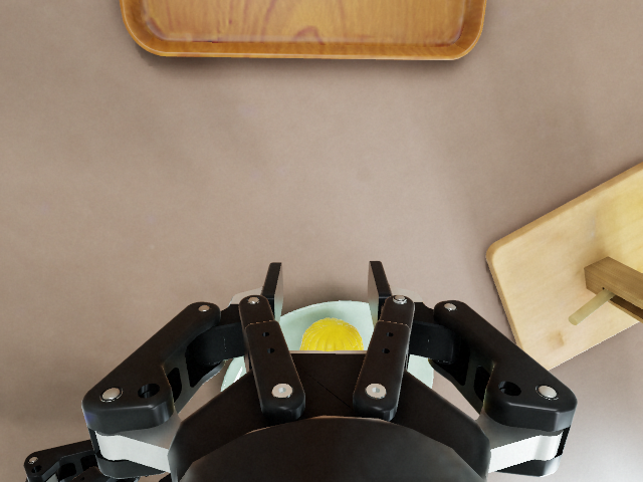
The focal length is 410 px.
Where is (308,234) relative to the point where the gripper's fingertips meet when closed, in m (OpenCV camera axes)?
(-0.012, -0.024, 0.099)

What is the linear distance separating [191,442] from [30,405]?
0.303 metres

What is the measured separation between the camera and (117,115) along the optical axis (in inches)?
10.06

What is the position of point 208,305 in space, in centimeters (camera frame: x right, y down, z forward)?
(-4.4, 2.5, 15.9)

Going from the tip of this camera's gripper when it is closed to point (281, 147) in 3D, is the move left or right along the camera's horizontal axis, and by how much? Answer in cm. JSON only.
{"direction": "left", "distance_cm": 2.9}

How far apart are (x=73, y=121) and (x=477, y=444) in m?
0.274

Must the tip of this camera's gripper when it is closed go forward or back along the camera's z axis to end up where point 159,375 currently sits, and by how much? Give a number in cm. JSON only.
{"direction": "back", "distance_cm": 8.9}

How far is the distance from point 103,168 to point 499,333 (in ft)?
0.824

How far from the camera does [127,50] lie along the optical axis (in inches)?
9.59

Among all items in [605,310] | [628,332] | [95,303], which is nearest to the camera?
[95,303]

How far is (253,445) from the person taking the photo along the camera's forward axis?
0.074m

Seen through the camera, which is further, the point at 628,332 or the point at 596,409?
the point at 596,409

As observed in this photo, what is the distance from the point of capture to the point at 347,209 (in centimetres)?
30.8

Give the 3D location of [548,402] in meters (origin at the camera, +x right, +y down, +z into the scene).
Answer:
(0.061, 0.044, 0.111)

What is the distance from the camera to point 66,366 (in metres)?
0.313

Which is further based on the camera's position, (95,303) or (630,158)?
(630,158)

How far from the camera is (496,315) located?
14.72 inches

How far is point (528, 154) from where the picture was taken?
318 millimetres

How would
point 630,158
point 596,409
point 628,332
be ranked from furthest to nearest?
point 596,409 → point 628,332 → point 630,158

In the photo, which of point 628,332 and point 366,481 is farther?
point 628,332

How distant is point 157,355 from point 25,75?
21.0 cm

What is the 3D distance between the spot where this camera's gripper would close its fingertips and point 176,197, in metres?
0.133

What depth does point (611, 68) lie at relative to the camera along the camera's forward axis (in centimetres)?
30.4

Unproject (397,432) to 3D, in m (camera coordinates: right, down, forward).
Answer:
(0.014, 0.036, 0.076)

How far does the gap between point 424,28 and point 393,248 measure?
15.7 centimetres

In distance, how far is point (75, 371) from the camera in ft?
1.038

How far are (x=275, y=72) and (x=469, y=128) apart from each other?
0.146 metres
